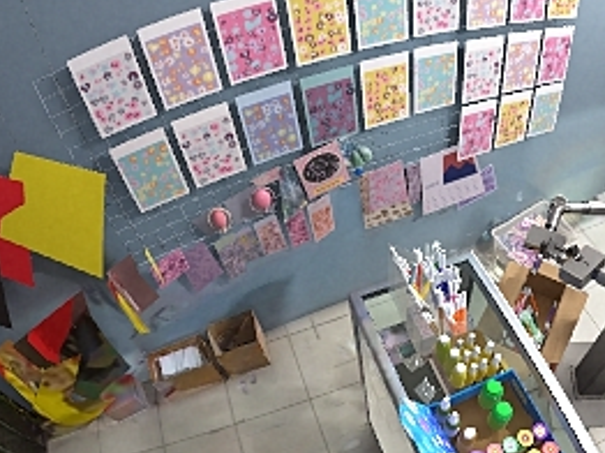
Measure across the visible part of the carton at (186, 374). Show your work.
Real span: about 27.2 cm
Edge pixels: (174, 344), (193, 392)
Span in the image = sqrt((193 - 174)^2 + (392 - 344)^2) = 52 px
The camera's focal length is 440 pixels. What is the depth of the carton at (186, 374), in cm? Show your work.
Depth = focal length * real span / span in the image = 440 * 27.2 / 52 = 230.2 cm
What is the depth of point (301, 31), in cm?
124.0
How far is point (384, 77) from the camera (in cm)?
149.7
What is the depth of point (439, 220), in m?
2.341
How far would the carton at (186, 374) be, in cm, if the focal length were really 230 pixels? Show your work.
Depth = focal length * real span / span in the image = 230 * 27.2 / 52 = 120.3 cm
